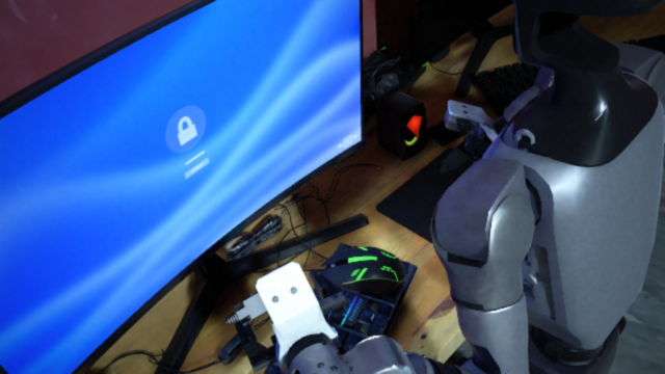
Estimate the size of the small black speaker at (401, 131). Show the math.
Actual size ≈ 12.9 cm
Opposite edges: (398, 91), (404, 160)
Size in pixels = √((404 − 398)² + (160 − 91)²) = 69 px
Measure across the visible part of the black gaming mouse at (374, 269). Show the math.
Actual size ≈ 12.0 cm
Opposite edges: (324, 261), (405, 275)
Size in pixels = √((405 − 324)² + (275 − 261)²) = 82 px
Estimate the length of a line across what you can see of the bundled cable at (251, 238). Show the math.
Actual size ≈ 11.5 cm
Opposite edges: (226, 254), (283, 220)
Size in pixels = √((283 − 226)² + (254 − 220)²) = 66 px
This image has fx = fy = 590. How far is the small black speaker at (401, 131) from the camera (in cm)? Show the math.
Distance from the camera = focal length × actual size / size in pixels = 590 × 12.9 / 69 = 110.3 cm
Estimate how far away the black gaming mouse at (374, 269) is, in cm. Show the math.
Distance from the camera = focal length × actual size / size in pixels = 590 × 12.0 / 82 = 86.3 cm
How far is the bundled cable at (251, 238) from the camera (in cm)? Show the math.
Distance from the camera = focal length × actual size / size in pixels = 590 × 11.5 / 66 = 102.8 cm
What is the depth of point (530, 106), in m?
0.595
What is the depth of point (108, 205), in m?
0.660
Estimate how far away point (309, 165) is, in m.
0.933
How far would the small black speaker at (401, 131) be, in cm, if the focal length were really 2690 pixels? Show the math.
Distance from the camera = focal length × actual size / size in pixels = 2690 × 12.9 / 69 = 502.9 cm
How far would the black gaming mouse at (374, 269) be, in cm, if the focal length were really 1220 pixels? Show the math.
Distance from the camera = focal length × actual size / size in pixels = 1220 × 12.0 / 82 = 178.5 cm
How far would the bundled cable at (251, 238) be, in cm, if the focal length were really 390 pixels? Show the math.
Distance from the camera = focal length × actual size / size in pixels = 390 × 11.5 / 66 = 68.0 cm
